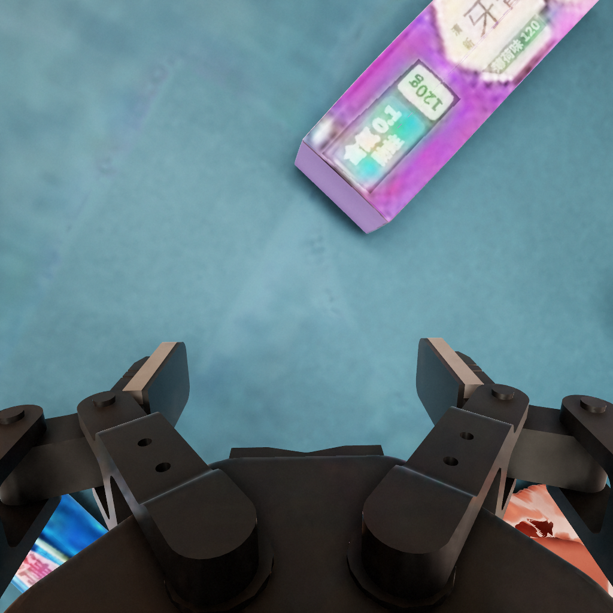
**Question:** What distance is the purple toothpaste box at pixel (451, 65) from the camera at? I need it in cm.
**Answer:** Approximately 18.9 cm.

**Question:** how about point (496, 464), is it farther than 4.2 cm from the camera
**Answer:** Yes.

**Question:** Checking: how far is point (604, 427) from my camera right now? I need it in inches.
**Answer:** Approximately 3.5 in.

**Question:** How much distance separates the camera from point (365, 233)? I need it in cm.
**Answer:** Approximately 23.0 cm.

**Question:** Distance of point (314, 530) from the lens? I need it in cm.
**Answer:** Approximately 6.5 cm.

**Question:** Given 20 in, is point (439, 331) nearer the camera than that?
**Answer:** Yes.

